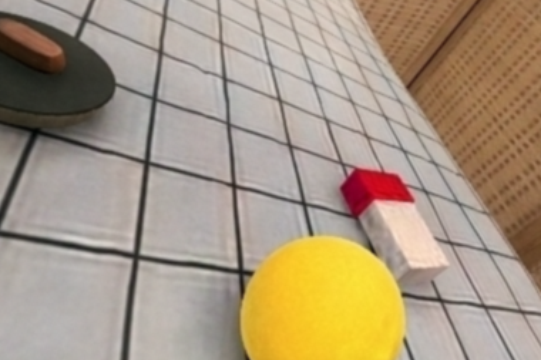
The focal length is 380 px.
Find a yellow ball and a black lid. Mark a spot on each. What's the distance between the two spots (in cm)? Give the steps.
Yellow ball: pixel (338, 325), depth ≈ 9.7 cm
Black lid: pixel (73, 90), depth ≈ 14.5 cm
Offset across the image ≈ 12.3 cm
Depth offset = 14.5 − 9.7 = 4.8 cm
Total distance = √(offset across the image² + depth offset²) = √(12.3² + 4.8²) = 13.2 cm
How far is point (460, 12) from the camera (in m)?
0.800
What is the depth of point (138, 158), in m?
0.159
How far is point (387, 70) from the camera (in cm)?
45.7
